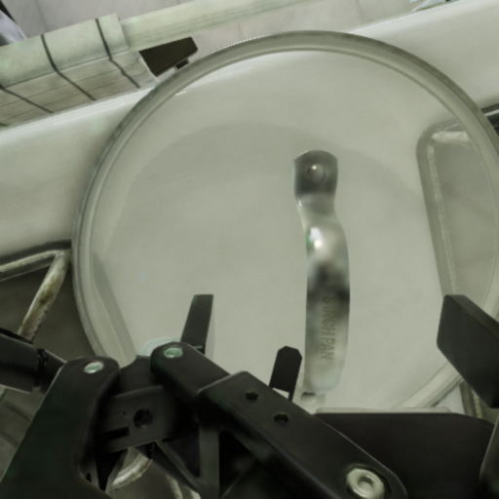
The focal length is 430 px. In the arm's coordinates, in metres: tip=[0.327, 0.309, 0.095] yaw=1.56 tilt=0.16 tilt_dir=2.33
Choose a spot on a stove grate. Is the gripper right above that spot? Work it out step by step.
Stove grate: at (43, 298)
Where the gripper would land: (306, 294)
Offset right in the picture ≈ -0.107 m
Offset up in the picture ≈ 0.001 m
Picture right, in the arm's axes = (cos(yaw), sin(yaw)) = (cos(1.56), sin(1.56)) = (0.011, 1.000)
Picture up, in the arm's axes = (-sin(yaw), cos(yaw)) = (-1.000, 0.011)
Move = offset right × picture right + offset up × picture up = -0.107 × (0.011, 1.000) + 0.001 × (-1.000, 0.011) = (-0.002, -0.107) m
Goal = tip + move = (0.327, 0.309) + (-0.002, -0.107) = (0.325, 0.202) m
Length of the move = √((-0.002)² + (-0.107)²) = 0.107 m
Lined up (within 0.02 m)? 0.107 ≥ 0.02, so no
